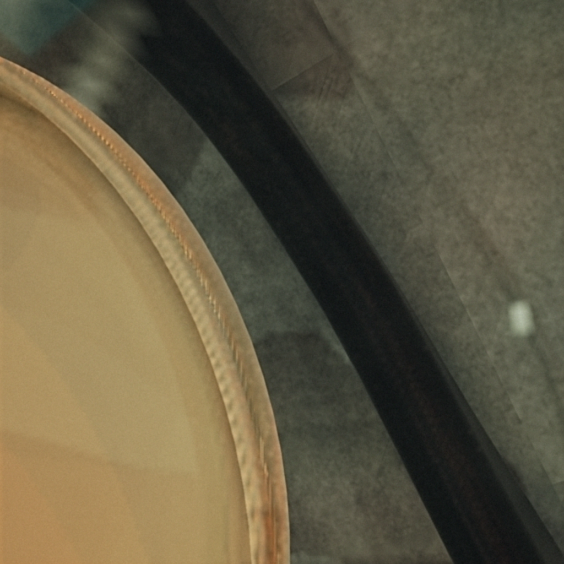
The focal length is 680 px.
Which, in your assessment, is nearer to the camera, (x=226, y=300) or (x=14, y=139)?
(x=226, y=300)

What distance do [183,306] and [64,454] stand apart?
3.8cm

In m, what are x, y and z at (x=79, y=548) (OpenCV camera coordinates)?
(-0.038, 0.050, 0.127)

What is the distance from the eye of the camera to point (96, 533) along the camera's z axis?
126 mm

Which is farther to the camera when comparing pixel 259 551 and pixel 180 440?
pixel 180 440

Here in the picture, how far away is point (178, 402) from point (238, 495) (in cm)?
1.9

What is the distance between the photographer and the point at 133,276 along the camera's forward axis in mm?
122

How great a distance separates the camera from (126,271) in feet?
0.403

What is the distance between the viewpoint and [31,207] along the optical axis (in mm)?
129

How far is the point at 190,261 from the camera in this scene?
10.0cm

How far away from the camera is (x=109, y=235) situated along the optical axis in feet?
0.406

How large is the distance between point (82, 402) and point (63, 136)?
0.049 meters

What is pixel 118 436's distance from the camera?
4.88 inches

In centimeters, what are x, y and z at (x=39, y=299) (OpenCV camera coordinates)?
(-4.6, 0.3, 12.9)

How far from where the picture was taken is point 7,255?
131 millimetres

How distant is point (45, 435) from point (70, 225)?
4.0 centimetres

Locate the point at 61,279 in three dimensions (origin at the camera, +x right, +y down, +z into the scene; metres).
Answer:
(-0.041, 0.000, 0.127)

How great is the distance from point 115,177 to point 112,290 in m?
0.029

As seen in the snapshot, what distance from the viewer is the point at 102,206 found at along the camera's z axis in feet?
0.406

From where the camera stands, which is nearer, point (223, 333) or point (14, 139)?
point (223, 333)
